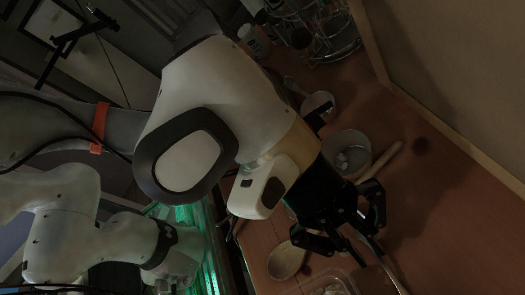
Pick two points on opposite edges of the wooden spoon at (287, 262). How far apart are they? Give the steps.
Physical size ≈ 5.6 cm
Edge pixels: (271, 252), (298, 269)
Apparent size = √((298 − 271)² + (269 − 252)²) = 32 px
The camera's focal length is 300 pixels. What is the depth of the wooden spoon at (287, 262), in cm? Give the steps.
Depth = focal length × physical size / apparent size = 300 × 5.6 / 32 = 52.5 cm
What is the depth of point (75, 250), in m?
0.544
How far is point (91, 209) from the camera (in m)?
0.604
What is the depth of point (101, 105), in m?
0.384
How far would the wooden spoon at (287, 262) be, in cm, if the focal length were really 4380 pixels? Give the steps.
Depth = focal length × physical size / apparent size = 4380 × 5.6 / 32 = 766.5 cm
